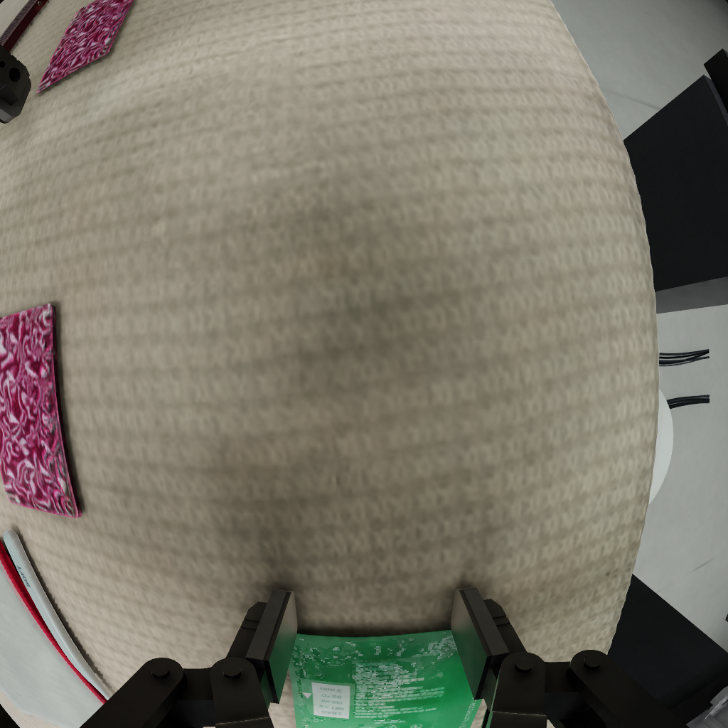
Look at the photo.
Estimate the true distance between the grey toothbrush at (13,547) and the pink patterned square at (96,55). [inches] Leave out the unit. 10.1
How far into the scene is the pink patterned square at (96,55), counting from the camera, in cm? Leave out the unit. 10.0
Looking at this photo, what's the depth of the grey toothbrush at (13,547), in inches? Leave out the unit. 4.0
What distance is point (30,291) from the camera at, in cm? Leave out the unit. 10.6
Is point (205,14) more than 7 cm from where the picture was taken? Yes.
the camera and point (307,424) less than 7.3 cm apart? No.
